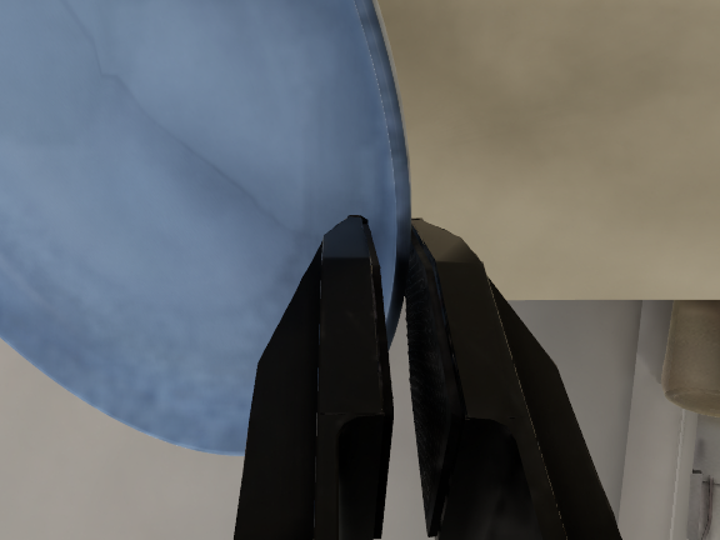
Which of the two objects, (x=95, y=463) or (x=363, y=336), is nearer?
(x=363, y=336)

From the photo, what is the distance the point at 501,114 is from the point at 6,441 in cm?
53.4

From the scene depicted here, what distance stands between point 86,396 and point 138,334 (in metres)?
0.027

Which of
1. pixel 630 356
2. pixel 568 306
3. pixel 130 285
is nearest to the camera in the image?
pixel 130 285

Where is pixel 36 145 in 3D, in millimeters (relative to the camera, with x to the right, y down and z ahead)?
(-94, -36, 160)

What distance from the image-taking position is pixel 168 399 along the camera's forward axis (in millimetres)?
179

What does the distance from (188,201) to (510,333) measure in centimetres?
9.8

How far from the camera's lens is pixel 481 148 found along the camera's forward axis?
388 millimetres

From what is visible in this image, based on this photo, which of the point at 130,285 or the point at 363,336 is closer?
the point at 363,336

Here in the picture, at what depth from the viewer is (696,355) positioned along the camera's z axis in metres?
1.422

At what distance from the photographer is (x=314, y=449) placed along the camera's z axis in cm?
5.8

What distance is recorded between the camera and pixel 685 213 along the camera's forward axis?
15.43 inches

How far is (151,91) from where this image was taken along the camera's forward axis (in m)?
0.128

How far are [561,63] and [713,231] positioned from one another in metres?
0.189

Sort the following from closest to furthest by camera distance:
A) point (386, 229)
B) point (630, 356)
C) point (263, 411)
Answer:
point (263, 411), point (386, 229), point (630, 356)

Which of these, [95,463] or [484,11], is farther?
[95,463]

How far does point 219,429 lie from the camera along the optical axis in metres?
0.164

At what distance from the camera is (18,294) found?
193 millimetres

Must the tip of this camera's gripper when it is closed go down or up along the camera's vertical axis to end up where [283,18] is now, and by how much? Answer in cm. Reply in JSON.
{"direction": "up", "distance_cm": 3.8}

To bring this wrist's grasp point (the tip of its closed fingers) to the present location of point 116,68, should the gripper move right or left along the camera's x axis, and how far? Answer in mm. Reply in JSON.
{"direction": "left", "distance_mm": 63}

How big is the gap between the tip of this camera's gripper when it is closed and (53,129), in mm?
108

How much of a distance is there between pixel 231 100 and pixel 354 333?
76 mm

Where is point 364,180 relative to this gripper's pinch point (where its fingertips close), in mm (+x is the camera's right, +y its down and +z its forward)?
(-6, -10, 6)

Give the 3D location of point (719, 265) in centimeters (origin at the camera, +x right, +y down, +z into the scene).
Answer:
(27.1, -0.3, 44.0)

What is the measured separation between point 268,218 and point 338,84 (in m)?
0.041

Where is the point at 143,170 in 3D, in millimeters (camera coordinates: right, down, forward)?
(-56, -26, 145)

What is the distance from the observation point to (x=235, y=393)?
0.166 meters
